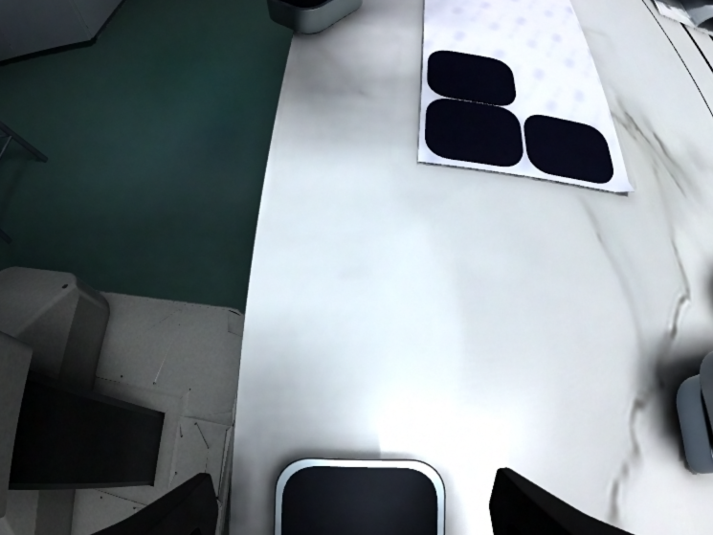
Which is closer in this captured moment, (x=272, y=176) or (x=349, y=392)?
(x=349, y=392)

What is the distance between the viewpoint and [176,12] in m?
1.48

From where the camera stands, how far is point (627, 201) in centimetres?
20.4

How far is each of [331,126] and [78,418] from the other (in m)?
0.43

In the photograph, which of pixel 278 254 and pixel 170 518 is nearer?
pixel 170 518

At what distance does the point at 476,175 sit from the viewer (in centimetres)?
20.9

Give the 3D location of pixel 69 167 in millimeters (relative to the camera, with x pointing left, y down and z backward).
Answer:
(893, -323, -1162)

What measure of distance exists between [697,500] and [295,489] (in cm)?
18.0

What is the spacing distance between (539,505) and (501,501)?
0.86 inches

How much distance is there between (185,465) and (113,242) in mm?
692

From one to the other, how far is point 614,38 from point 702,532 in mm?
327

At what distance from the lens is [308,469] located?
0.443 ft

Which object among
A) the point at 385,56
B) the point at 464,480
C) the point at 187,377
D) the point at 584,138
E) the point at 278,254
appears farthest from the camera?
the point at 187,377

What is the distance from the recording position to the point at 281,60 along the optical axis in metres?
1.31

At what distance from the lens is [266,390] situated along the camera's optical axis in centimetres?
16.8

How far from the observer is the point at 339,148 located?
21.7cm

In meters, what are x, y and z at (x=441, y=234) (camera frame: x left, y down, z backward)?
(-0.038, -0.015, -0.196)

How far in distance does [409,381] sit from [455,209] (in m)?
0.08

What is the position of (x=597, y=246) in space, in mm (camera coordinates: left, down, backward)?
(-117, -12, -193)

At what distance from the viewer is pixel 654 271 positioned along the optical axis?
0.19 metres

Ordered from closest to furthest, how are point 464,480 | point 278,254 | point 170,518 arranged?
point 170,518 → point 464,480 → point 278,254

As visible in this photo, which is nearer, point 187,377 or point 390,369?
point 390,369

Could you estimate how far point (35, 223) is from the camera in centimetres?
108.3
